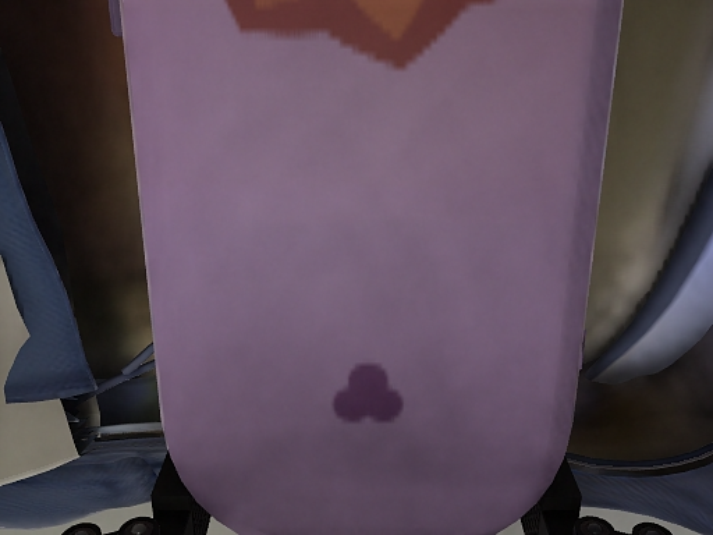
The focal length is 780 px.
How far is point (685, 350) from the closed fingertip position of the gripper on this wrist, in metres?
0.116

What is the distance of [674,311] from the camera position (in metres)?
0.221

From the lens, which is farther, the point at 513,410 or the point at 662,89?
the point at 662,89

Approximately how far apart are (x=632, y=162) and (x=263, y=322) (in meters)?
0.118

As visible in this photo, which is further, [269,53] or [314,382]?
[314,382]

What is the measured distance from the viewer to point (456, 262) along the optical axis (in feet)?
0.429

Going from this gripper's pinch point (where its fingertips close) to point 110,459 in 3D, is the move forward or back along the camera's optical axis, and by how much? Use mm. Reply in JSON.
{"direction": "forward", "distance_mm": 58}

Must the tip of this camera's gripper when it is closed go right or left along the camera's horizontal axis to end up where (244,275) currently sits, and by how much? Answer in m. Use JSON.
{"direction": "left", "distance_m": 0.021}

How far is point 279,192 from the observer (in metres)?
0.126

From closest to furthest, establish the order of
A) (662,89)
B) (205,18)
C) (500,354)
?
(205,18) < (500,354) < (662,89)

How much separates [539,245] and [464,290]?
15 millimetres

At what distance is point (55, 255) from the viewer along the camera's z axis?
0.187 meters

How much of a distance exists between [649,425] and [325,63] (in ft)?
0.524

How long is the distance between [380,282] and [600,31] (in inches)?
2.07

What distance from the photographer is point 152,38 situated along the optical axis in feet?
0.386

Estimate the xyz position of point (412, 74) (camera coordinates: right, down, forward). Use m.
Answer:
(0.009, -0.030, 0.120)

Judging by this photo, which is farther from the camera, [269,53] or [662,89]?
[662,89]

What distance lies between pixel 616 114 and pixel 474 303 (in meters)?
0.088

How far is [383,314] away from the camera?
134 mm

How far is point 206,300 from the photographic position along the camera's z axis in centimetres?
13.3

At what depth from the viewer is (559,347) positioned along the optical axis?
13.6 centimetres

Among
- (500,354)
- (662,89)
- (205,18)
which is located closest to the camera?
(205,18)

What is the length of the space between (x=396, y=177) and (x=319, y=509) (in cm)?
6.7

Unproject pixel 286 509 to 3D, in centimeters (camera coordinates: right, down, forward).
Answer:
(-1.3, 4.6, 14.9)

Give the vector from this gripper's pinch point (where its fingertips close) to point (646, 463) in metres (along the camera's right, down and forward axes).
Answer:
(0.071, 0.002, 0.028)

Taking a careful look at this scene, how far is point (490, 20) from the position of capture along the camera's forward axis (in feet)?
0.383

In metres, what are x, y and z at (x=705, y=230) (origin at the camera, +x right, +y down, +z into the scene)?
(0.093, -0.010, 0.206)
